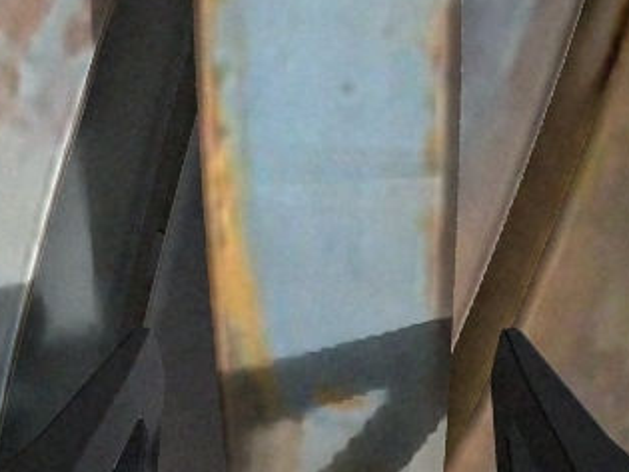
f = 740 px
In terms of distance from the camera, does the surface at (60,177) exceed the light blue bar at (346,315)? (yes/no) yes
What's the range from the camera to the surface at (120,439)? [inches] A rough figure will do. roughly 4 in
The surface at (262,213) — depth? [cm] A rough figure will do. roughly 12 cm
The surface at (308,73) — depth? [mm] roughly 114 mm
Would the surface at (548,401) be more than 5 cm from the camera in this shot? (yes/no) yes
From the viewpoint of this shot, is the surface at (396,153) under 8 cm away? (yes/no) no
